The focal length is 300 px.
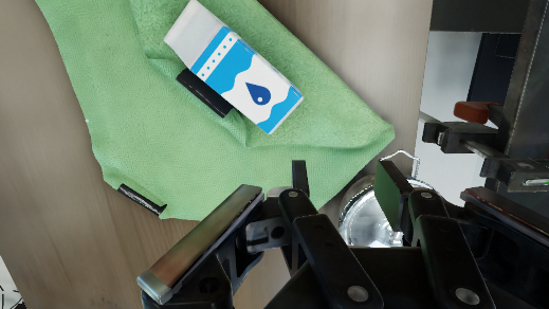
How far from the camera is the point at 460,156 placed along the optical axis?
1074 millimetres

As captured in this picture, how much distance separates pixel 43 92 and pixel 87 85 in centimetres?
4.3

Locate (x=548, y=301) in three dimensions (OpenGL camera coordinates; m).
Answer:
(0.088, -0.047, -0.099)

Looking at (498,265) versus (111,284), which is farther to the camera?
(111,284)

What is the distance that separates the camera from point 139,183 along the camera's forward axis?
299mm

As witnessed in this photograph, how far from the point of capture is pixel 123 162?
0.290 meters

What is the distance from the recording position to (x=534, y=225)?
3.86 inches

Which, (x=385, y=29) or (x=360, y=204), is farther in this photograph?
(x=360, y=204)

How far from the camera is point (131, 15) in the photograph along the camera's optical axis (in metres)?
0.241

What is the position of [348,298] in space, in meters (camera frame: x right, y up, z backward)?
(0.017, -0.034, -0.071)

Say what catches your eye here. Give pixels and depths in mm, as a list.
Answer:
- silver pot (362,183): 286 mm

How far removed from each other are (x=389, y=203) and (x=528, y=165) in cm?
16.2

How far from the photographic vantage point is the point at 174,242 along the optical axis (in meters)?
0.330

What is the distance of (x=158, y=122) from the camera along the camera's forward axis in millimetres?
276

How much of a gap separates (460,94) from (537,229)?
1054mm

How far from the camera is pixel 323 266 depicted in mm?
82

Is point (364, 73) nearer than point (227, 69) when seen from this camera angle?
No

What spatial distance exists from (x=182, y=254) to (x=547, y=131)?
30.8 centimetres
